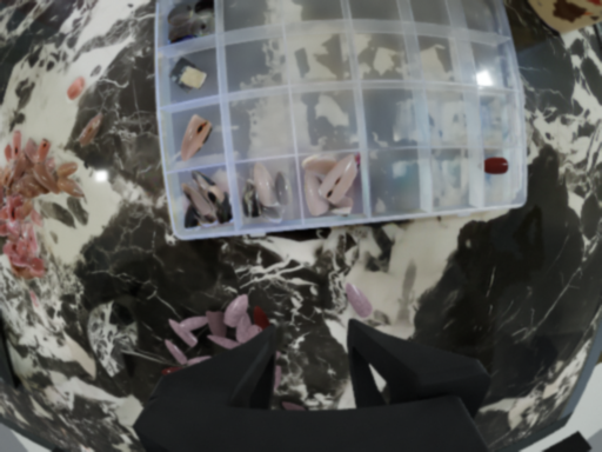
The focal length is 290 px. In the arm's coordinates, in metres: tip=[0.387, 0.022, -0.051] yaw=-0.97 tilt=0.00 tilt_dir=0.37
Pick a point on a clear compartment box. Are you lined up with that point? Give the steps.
Clear compartment box: at (427, 135)
Where the gripper would land: (309, 298)
Offset right in the picture: about 0.058 m
Offset up in the picture: about 0.091 m
Picture right, in the arm's axes = (cos(yaw), sin(yaw)) = (cos(-0.97), sin(-0.97)) = (0.565, -0.825)
Picture up, in the arm's axes = (-sin(yaw), cos(yaw)) = (0.825, 0.565)
Move = offset right * picture right + offset up * picture up = 0.058 * (0.565, -0.825) + 0.091 * (0.825, 0.565) = (0.108, 0.004) m
Goal = tip + move = (0.387, 0.022) + (0.108, 0.004) = (0.495, 0.026) m
Length of the move = sqrt(0.108^2 + 0.004^2) = 0.108 m
Lined up (within 0.02 m)? 0.108 >= 0.02, so no
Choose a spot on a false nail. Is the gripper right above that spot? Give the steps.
False nail: at (267, 184)
Where the gripper would land: (309, 298)
Offset right in the picture: about -0.022 m
Offset up in the picture: about 0.066 m
Picture right, in the arm's axes = (cos(yaw), sin(yaw)) = (cos(-0.97), sin(-0.97)) = (0.565, -0.825)
Picture up, in the arm's axes = (-sin(yaw), cos(yaw)) = (0.825, 0.565)
Move = offset right * picture right + offset up * picture up = -0.022 * (0.565, -0.825) + 0.066 * (0.825, 0.565) = (0.042, 0.055) m
Goal = tip + move = (0.387, 0.022) + (0.042, 0.055) = (0.429, 0.077) m
Length of the move = sqrt(0.042^2 + 0.055^2) = 0.069 m
Lined up (within 0.02 m)? 0.069 >= 0.02, so no
